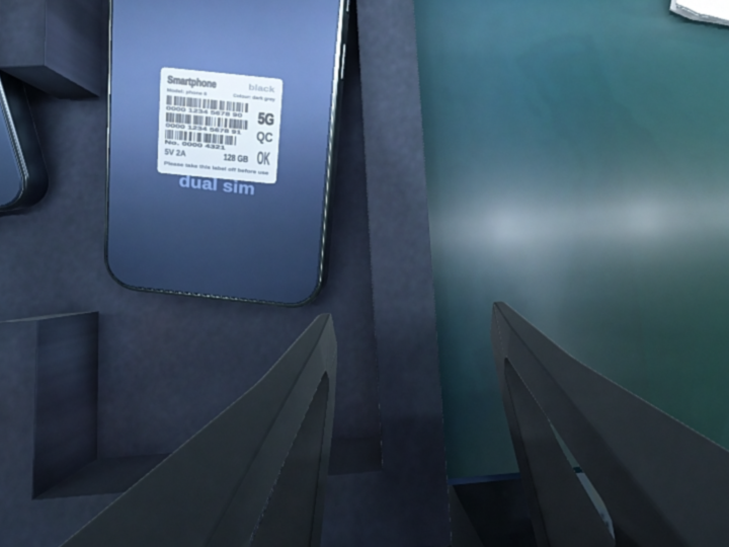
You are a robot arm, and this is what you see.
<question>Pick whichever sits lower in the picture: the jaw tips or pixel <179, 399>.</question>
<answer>pixel <179, 399></answer>
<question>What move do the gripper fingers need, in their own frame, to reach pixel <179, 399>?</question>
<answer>left by 0.083 meters, then down by 0.045 meters, then forward by 0.014 meters</answer>
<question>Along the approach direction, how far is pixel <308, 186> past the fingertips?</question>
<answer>0.043 meters</answer>
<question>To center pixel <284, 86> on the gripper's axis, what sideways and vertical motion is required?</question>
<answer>left by 0.039 meters, then up by 0.053 meters</answer>
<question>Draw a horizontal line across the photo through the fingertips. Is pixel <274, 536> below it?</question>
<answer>yes</answer>
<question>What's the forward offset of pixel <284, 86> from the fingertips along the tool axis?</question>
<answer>0.057 meters</answer>
